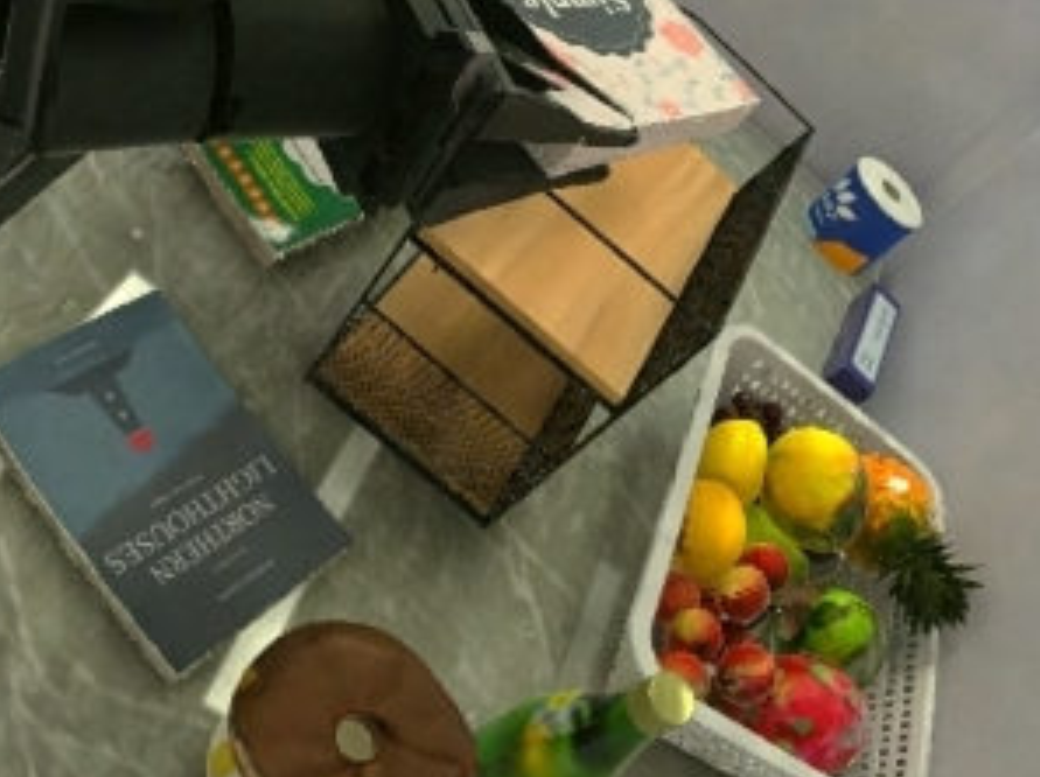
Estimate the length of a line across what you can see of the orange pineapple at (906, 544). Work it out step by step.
Real size ≈ 7.1 cm
Opposite edges: (875, 573), (941, 514)
Apparent size = sqrt((941 - 875)^2 + (573 - 514)^2) = 89 px
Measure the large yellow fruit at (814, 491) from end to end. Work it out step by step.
Real size ≈ 8.9 cm
Opposite edges: (814, 427), (814, 548)
Apparent size = 548 - 427 = 121 px
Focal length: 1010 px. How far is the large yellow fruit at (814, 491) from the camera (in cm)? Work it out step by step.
Distance = focal length * real size / apparent size = 1010 * 8.9 / 121 = 74.3 cm
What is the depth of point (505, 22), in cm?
33.7
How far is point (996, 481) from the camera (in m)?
0.797
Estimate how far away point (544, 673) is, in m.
0.650
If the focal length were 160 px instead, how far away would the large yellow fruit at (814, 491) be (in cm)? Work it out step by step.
Distance = focal length * real size / apparent size = 160 * 8.9 / 121 = 11.8 cm
